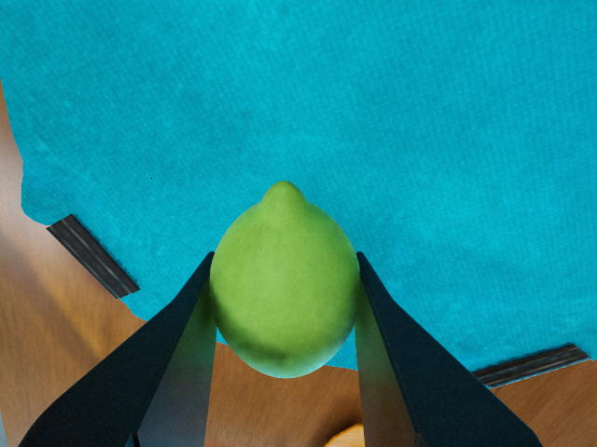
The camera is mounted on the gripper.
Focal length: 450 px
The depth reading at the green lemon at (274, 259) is 11.5 centimetres.
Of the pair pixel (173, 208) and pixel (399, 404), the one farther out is pixel (173, 208).
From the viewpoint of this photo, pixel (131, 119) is 18.0 centimetres away.
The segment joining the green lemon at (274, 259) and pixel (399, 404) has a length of 4.5 centimetres.
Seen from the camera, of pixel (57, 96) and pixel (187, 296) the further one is pixel (57, 96).
